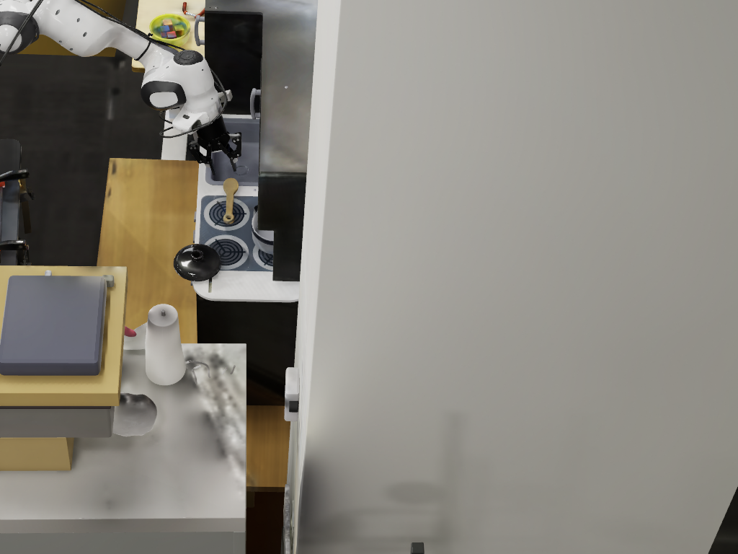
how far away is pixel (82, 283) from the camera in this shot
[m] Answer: roughly 3.26 m
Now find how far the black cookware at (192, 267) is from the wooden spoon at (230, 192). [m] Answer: roughly 0.29 m
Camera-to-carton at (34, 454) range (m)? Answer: roughly 3.29 m
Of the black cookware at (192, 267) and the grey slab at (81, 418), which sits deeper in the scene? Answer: the black cookware
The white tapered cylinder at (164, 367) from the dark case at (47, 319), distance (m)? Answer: roughly 0.35 m
